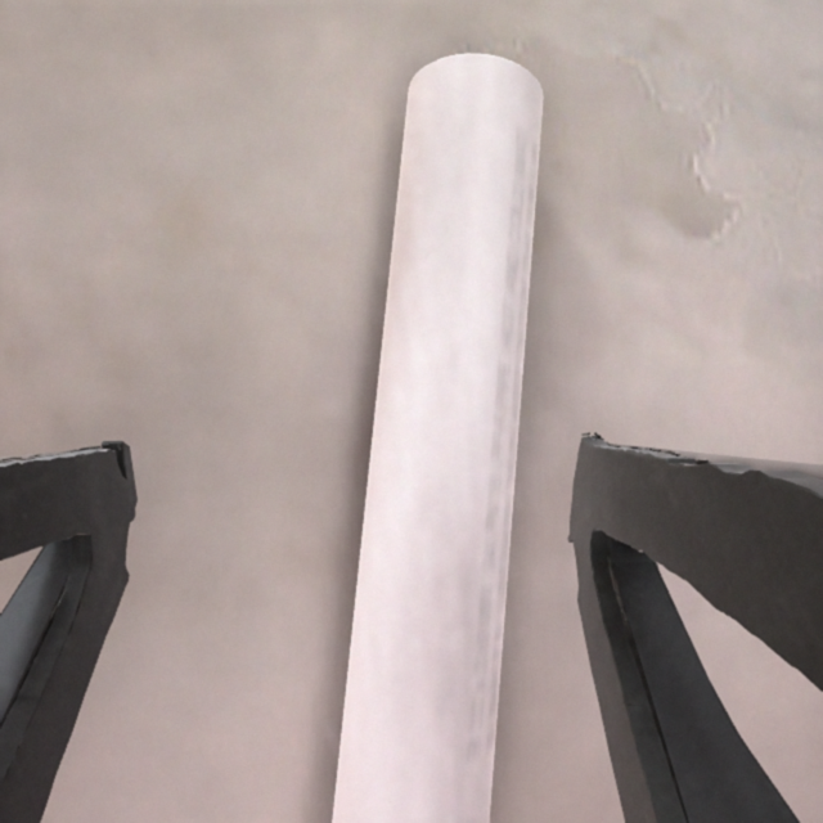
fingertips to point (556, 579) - right: 43 mm, down: 56 mm, forward: 52 mm
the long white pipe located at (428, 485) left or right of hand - right
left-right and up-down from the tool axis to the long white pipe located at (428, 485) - right: 12 mm, down: 19 mm
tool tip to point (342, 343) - 76 mm
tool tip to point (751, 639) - 126 mm
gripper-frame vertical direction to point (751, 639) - down
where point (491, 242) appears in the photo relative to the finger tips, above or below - above
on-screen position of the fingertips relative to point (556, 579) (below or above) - above
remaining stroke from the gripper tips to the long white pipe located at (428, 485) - 33 mm
